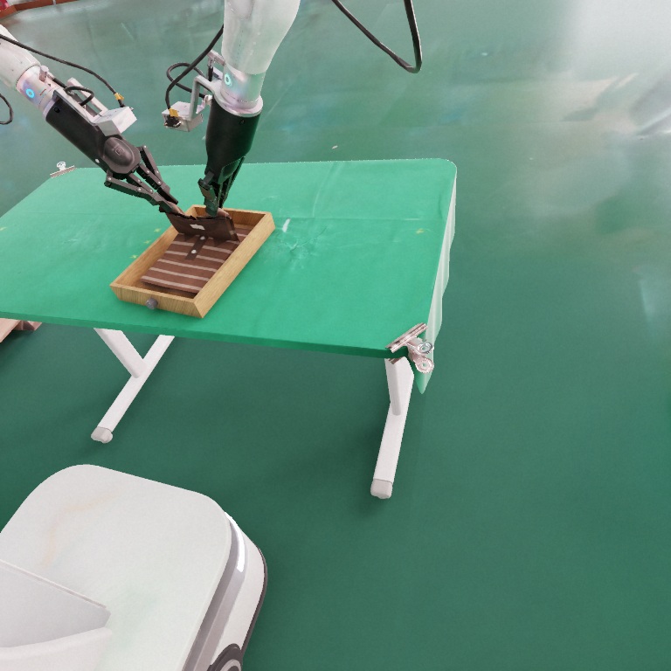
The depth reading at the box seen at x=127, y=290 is 853 millimeters.
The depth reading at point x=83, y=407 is 1625 millimeters.
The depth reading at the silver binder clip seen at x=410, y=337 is 695 millimeters.
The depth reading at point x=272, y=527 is 1220 millimeters.
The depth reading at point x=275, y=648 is 1030 millimeters.
